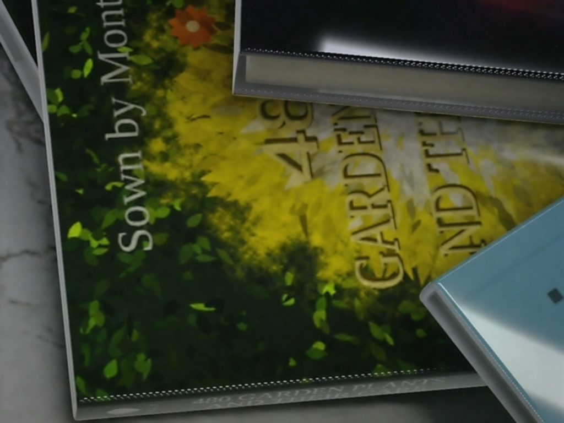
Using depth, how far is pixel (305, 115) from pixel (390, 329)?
Roughly 0.065 metres in a straight line.
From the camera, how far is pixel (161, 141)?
Approximately 0.471 metres.
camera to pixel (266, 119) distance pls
Looks like 0.478 metres.
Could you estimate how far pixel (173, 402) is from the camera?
I'd say 0.444 metres.
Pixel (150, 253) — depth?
Somewhere near 0.456 metres.
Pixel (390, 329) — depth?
0.457 metres.
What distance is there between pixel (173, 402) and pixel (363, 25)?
About 0.109 metres apart.
